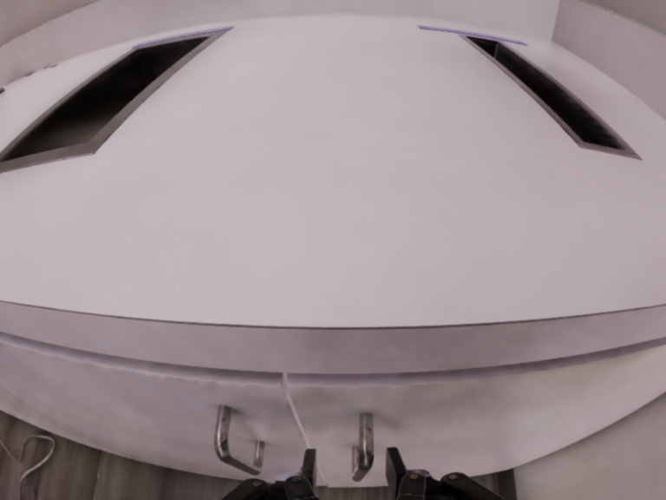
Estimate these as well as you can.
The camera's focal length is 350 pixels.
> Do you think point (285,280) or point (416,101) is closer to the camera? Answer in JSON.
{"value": "point (285,280)"}
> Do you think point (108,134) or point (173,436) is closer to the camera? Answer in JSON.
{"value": "point (108,134)"}
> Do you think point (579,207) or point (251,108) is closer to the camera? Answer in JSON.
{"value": "point (579,207)"}
